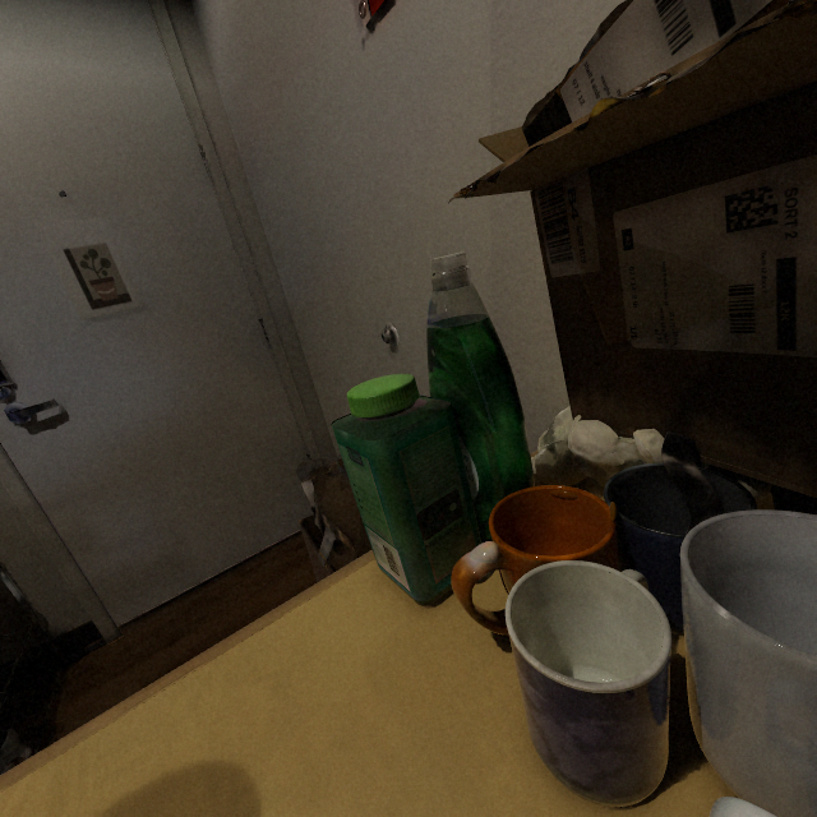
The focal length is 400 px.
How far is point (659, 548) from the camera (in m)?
0.253
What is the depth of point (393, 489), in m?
0.306
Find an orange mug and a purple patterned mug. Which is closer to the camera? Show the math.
Orange mug: pixel (547, 536), depth ≈ 33.3 cm
Purple patterned mug: pixel (587, 637), depth ≈ 25.5 cm
Compare the depths: 25.5 < 33.3
Answer: purple patterned mug
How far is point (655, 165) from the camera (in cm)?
24.2
